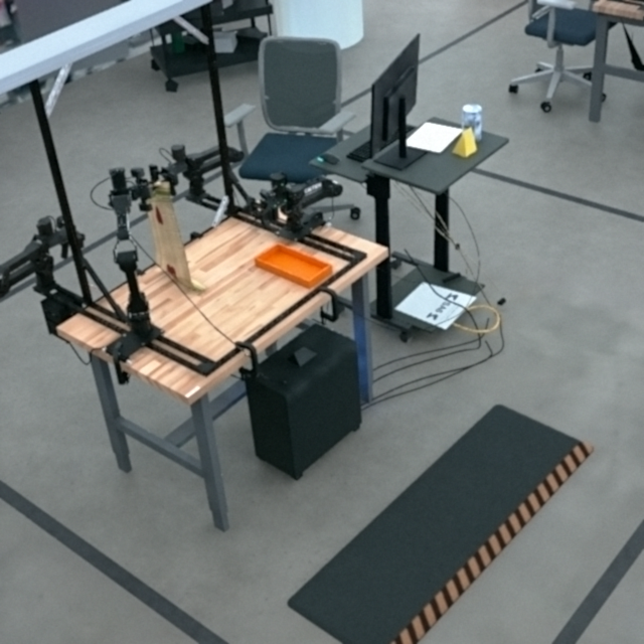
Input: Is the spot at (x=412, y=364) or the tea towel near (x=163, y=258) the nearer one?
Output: The tea towel near (x=163, y=258).
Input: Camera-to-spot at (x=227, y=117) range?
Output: 5.85m.
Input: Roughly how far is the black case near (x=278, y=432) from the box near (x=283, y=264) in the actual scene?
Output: 0.72m.
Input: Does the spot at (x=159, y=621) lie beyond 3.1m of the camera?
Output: Yes.
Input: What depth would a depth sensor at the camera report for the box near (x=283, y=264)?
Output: 4.54m.
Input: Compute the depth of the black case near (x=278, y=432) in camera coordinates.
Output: 4.52m.
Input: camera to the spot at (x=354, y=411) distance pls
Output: 4.80m.
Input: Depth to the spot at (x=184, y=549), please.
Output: 4.37m.
